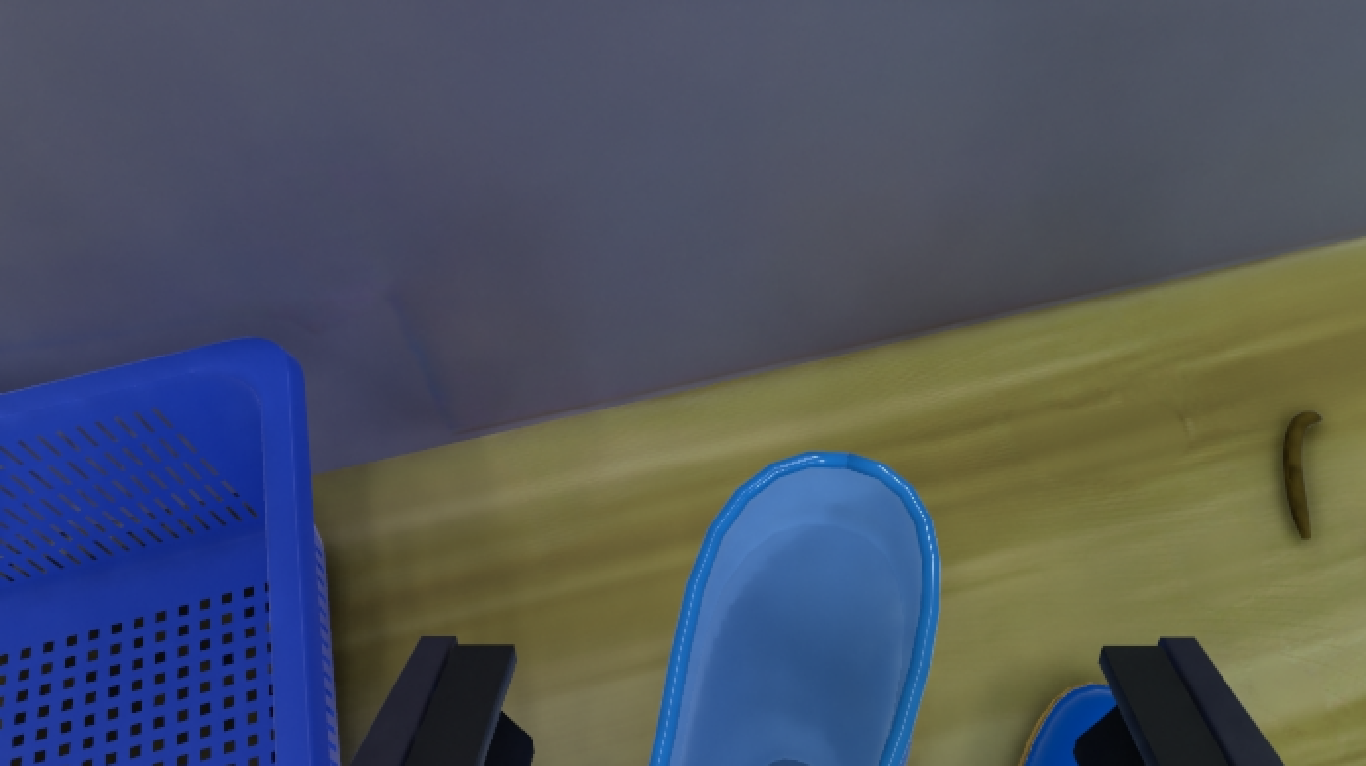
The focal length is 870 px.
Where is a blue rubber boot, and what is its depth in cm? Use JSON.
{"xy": [848, 592], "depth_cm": 14.6}
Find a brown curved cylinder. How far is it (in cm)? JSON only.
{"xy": [1298, 423], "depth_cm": 41.2}
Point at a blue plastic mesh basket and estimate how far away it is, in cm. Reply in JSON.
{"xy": [274, 456], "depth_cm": 30.3}
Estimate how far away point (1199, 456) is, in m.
0.412
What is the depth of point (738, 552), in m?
0.124
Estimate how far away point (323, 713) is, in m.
0.269
